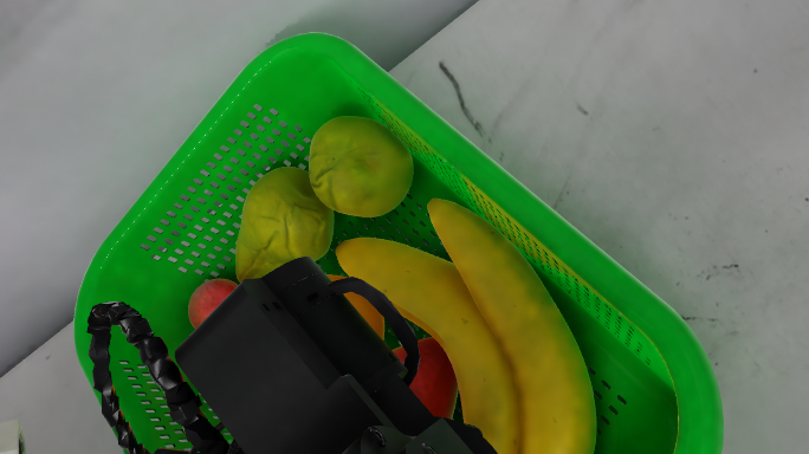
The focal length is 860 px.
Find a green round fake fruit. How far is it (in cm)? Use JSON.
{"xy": [374, 180], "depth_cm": 55.2}
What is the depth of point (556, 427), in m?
0.440
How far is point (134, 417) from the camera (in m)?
0.509
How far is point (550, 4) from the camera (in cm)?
59.8
